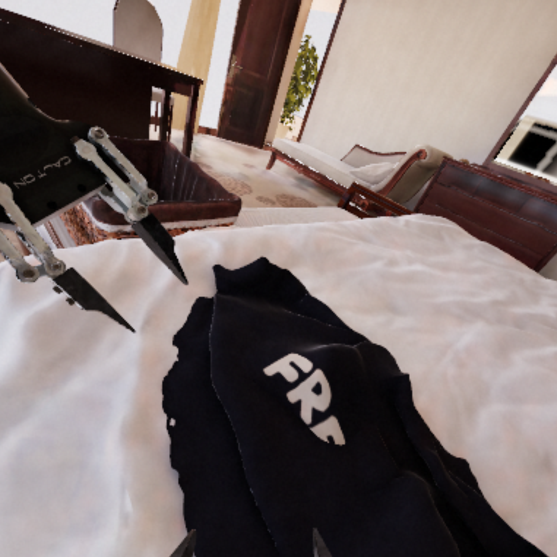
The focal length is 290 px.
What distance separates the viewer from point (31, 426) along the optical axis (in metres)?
0.25

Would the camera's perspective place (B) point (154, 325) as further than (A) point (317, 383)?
Yes

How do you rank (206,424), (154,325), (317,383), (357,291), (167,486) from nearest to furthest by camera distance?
1. (167,486)
2. (206,424)
3. (317,383)
4. (154,325)
5. (357,291)

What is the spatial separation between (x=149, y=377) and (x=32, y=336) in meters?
0.12

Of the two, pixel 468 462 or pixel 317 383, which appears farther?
pixel 468 462

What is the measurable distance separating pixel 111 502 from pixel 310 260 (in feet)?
1.67

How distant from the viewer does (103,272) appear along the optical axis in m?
0.36

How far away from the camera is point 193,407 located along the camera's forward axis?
0.29 meters

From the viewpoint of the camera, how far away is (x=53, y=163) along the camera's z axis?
174 mm

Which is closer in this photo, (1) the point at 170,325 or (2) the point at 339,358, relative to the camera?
(2) the point at 339,358

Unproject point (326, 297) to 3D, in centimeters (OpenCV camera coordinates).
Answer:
(8.9, 3.6, 53.8)

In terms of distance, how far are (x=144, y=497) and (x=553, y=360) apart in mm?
776

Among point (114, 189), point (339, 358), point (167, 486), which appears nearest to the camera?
point (114, 189)

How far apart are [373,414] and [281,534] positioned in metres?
0.16

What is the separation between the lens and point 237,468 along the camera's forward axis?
0.26 meters

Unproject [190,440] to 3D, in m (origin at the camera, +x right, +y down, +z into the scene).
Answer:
(-0.083, 0.154, 0.271)

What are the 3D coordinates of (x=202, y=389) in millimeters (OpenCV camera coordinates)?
(-81, 120, 309)

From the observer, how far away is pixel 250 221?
1183 millimetres

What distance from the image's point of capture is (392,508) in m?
0.25

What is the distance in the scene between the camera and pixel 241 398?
0.28m

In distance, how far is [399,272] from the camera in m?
0.72

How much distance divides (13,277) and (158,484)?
0.26m

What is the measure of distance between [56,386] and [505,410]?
0.59 metres
